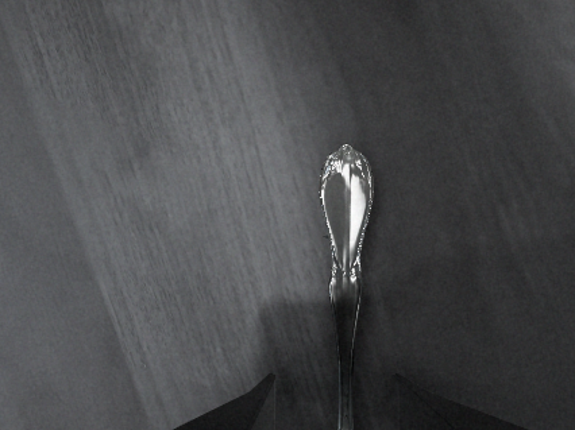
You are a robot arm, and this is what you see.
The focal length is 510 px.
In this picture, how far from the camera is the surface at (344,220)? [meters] About 0.177 meters.
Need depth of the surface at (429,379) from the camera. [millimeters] It's 190 millimeters away.
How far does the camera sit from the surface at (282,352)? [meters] 0.191 meters from the camera.
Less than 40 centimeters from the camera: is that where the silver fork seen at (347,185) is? Yes
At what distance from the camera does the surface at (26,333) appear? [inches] Roughly 7.7 inches.
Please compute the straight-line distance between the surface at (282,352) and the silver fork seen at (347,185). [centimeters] Around 6.8 centimeters.
